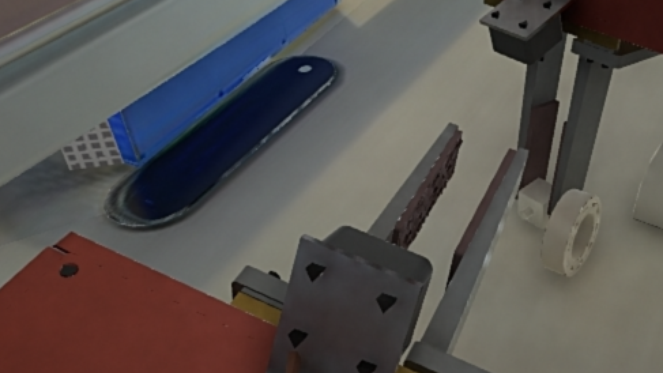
1. What distance separates the white tape core ring near (571, 244) from the camera in centimeters? Leave out the unit.
35.2
2. What's the depth to point (298, 278) in centimeters? Leave out the unit.
16.0
3. Distance of the dark blue elongated slab near (169, 180) from the lens in centimeters? Leave out the unit.
48.0
4. Straight-line distance, the dark blue elongated slab near (169, 180) to point (298, 278) in centimeters? Leave out the unit.
33.4
